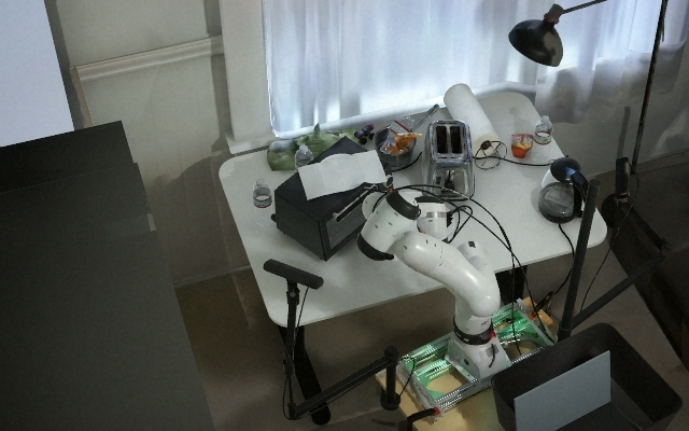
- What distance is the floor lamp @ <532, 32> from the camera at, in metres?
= 4.22
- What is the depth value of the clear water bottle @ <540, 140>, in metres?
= 4.60
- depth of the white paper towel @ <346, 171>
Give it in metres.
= 4.36
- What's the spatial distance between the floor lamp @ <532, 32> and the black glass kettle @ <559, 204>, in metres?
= 0.59
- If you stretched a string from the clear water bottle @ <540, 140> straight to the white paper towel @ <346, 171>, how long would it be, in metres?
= 0.73
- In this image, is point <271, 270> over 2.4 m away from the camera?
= Yes.
